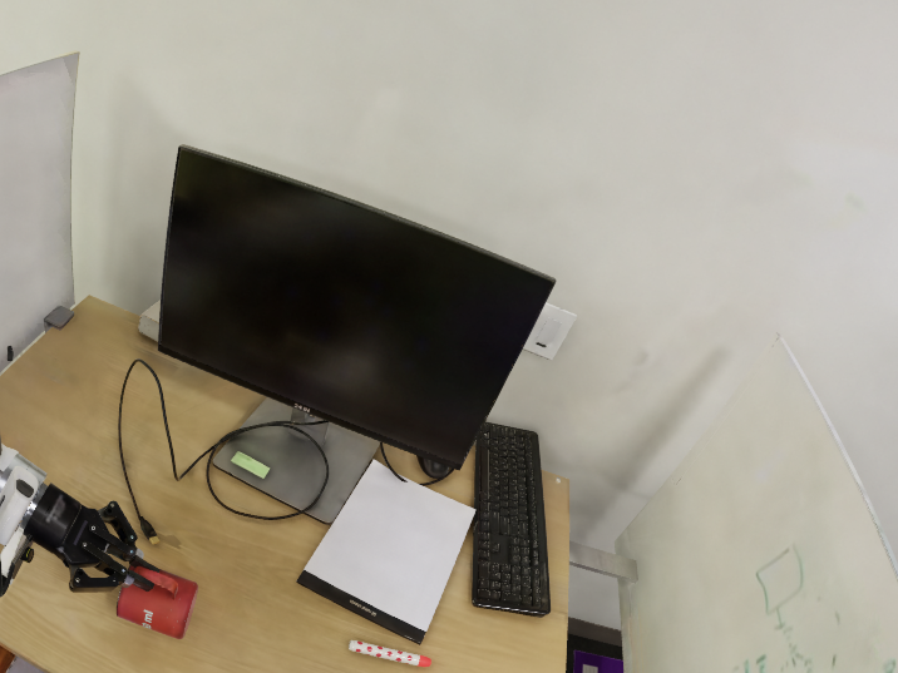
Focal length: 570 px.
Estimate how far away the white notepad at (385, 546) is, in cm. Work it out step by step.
True span ≈ 21.3 cm
Edges: (335, 521), (448, 578)
Span in pixels = sqrt((448 - 335)^2 + (578 - 521)^2) = 127 px
Distance from the camera = focal length * true span / span in pixels = 570 * 21.3 / 127 = 95.6 cm
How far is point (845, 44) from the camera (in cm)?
66.1
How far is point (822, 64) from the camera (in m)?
0.694
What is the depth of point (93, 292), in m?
1.232
